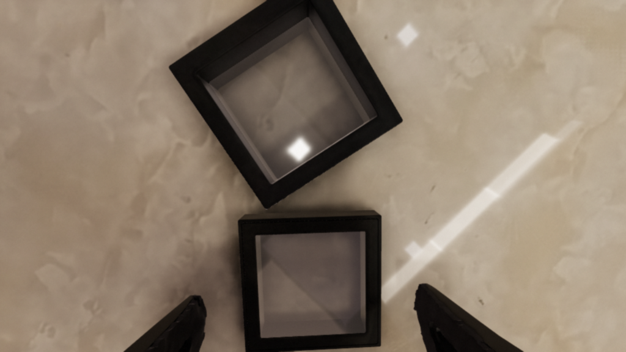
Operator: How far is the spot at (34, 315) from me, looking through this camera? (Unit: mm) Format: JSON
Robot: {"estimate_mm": 114}
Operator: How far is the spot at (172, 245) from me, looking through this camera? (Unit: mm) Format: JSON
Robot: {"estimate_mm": 113}
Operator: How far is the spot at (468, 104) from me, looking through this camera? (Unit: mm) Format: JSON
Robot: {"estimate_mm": 111}
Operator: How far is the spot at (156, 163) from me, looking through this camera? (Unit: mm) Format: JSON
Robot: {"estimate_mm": 108}
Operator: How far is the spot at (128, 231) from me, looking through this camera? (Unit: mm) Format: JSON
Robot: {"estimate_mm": 111}
